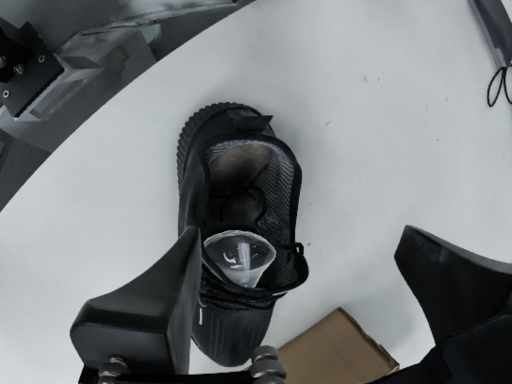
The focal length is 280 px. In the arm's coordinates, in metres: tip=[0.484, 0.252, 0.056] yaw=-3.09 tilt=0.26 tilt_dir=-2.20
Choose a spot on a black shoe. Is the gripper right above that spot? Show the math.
Black shoe: pixel (258, 168)
Spot straight below the gripper: (251, 194)
Offset right in the image ≈ 0.008 m
Offset up in the image ≈ 0.020 m
Image right, in the arm's axes = (cos(yaw), sin(yaw)) = (cos(-3.09), sin(-3.09)) = (-0.999, -0.052)
Image up, in the arm's axes = (-sin(yaw), cos(yaw)) = (0.052, -0.999)
Move = offset right × image right + offset up × image up = 0.008 × (-0.999, -0.052) + 0.020 × (0.052, -0.999) = (-0.007, -0.020) m
Goal = tip + move = (0.484, 0.252) + (-0.007, -0.020) = (0.477, 0.232) m
Length of the move = √((-0.007)² + (-0.020)²) = 0.021 m
Lined up (within 0.02 m)? 0.021 ≥ 0.02, so no
